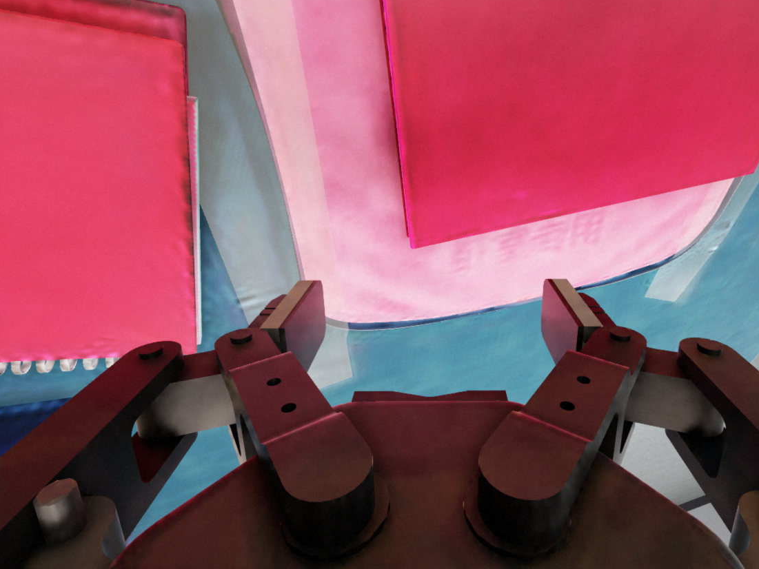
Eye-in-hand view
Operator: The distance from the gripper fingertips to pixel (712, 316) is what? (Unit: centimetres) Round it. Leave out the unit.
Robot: 38
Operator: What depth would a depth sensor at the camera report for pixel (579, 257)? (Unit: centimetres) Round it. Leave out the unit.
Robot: 29
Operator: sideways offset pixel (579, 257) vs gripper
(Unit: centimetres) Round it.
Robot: right 9
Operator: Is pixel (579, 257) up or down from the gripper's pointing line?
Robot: down
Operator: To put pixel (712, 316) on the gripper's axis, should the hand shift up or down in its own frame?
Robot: down
